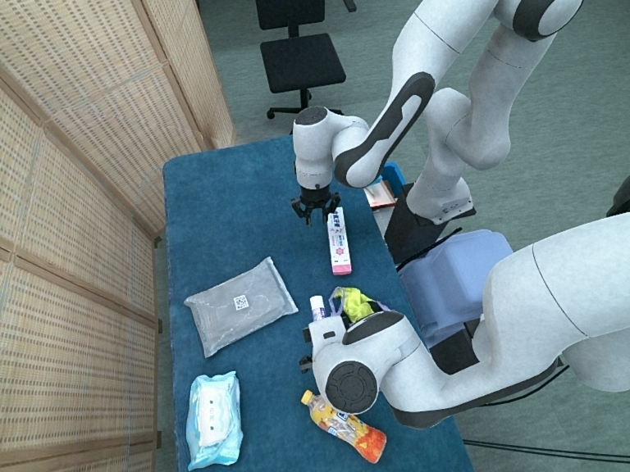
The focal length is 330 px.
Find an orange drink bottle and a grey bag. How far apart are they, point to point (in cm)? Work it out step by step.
Orange drink bottle: at (326, 420), depth ≈ 78.3 cm
Grey bag: at (270, 298), depth ≈ 96.0 cm
Gap across the image ≈ 30.4 cm
Depth gap = 96.0 − 78.3 = 17.7 cm
Total distance = √(gap across the image² + depth gap²) = √(30.4² + 17.7²) = 35.2 cm
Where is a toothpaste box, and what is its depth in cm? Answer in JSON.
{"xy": [343, 258], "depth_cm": 100.4}
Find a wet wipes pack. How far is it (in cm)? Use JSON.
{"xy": [223, 433], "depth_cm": 76.9}
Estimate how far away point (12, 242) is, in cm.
88.2
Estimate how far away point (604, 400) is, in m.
1.465
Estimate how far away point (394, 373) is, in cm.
48.3
